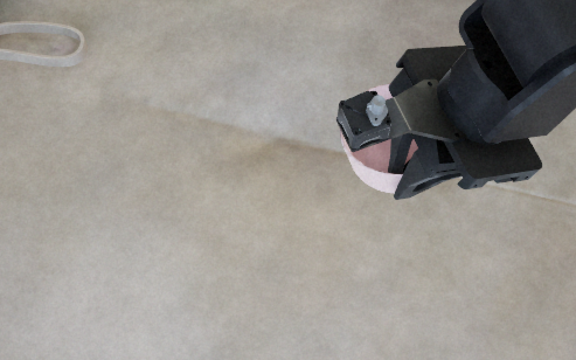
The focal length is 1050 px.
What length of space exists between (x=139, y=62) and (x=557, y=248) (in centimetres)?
40.6

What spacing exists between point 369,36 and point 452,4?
0.082m

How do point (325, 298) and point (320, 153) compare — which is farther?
point (320, 153)

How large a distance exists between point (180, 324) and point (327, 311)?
11.5 cm

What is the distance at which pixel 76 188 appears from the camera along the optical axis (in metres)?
0.891

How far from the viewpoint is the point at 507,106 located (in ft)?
2.041

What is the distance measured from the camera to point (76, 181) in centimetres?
89.4

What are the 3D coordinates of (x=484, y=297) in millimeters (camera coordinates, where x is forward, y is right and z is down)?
(794, 148, 88)

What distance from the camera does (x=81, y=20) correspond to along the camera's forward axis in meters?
0.991

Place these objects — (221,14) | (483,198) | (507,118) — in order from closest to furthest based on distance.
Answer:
(507,118) → (483,198) → (221,14)

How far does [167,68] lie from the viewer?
0.950 meters

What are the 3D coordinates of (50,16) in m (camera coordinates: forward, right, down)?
(0.997, -0.228, -0.156)

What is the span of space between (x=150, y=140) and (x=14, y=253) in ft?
0.492

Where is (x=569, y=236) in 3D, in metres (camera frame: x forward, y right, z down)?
(0.813, 0.217, 0.044)

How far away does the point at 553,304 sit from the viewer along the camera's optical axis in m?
0.785

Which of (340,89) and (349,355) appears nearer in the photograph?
(349,355)

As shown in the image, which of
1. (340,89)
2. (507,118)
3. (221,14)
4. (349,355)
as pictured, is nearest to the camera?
(507,118)

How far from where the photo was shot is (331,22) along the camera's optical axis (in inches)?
37.70

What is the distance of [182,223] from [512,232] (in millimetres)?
265

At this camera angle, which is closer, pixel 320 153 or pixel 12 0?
pixel 320 153

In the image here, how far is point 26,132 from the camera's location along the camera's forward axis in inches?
36.51

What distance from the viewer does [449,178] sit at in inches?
28.83

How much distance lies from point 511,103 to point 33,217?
0.440 m
